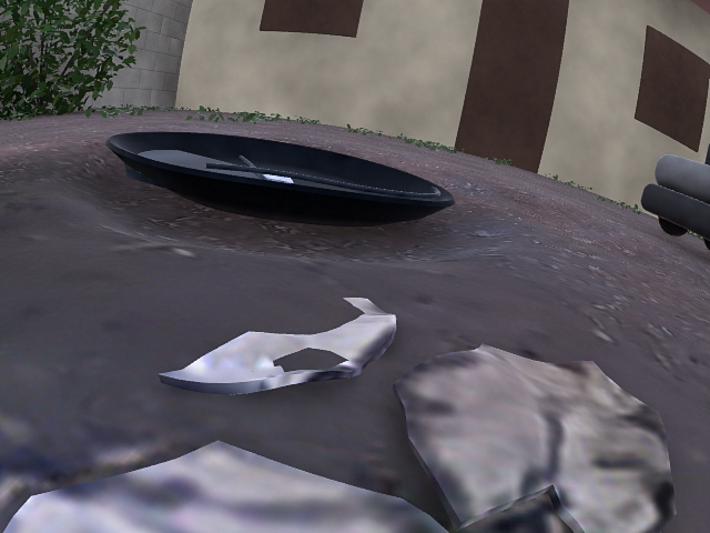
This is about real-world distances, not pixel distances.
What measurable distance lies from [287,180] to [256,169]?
12.4cm

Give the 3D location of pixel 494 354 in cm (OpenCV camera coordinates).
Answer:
(4.1, 2.6, 9.7)

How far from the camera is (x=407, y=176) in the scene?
474 mm

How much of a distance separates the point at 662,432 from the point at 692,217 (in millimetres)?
766

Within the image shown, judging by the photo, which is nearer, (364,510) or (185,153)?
(364,510)

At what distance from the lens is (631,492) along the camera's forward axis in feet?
0.164

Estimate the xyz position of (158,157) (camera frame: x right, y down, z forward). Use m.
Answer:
(-0.226, -0.125, 0.354)

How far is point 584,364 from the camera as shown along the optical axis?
0.099 metres

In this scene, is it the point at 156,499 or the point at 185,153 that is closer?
the point at 156,499

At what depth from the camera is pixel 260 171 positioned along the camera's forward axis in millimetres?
265

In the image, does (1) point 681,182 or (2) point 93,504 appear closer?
(2) point 93,504

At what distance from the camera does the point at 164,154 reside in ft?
1.220

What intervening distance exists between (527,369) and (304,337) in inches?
2.59

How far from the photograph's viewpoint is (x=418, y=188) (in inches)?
17.39

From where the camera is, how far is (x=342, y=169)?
0.507 m

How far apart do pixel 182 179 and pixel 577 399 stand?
27.3cm

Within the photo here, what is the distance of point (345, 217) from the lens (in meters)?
0.293
